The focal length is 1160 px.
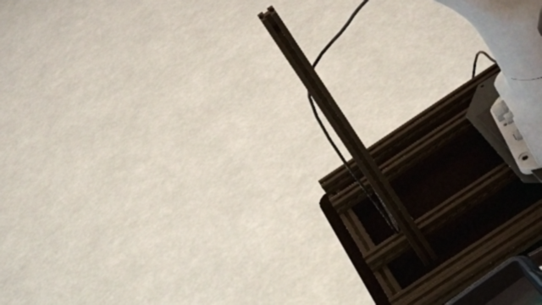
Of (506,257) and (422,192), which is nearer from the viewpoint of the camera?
(506,257)

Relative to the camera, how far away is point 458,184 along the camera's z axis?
1.610 metres

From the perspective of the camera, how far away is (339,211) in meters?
1.659

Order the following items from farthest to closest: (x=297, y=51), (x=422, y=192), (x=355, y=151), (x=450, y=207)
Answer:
(x=422, y=192) → (x=450, y=207) → (x=355, y=151) → (x=297, y=51)

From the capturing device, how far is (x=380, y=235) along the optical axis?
1617 mm

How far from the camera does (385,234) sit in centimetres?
161.5

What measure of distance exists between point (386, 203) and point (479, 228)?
0.148 m

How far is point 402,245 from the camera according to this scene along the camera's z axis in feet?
5.045

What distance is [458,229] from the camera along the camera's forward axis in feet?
5.074

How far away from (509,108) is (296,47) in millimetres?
305

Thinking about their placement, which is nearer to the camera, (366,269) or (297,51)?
(297,51)

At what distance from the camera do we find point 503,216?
4.987ft

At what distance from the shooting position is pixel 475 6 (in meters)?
1.296

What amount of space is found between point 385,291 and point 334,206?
189 mm

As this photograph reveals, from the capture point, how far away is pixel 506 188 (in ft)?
5.100

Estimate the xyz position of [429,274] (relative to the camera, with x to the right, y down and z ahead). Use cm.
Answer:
(19.8, 15.2, 145.5)

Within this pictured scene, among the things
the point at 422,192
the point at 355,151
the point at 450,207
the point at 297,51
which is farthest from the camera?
the point at 422,192

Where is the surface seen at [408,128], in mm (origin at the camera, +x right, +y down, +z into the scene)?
(200, -35, 1691)

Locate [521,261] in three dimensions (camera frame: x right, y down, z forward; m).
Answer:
(0.286, 0.124, 1.330)

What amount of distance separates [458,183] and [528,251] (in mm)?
188

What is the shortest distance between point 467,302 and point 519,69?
10.89 inches

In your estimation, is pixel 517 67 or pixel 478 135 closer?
pixel 517 67

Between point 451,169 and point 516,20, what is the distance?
0.380 metres
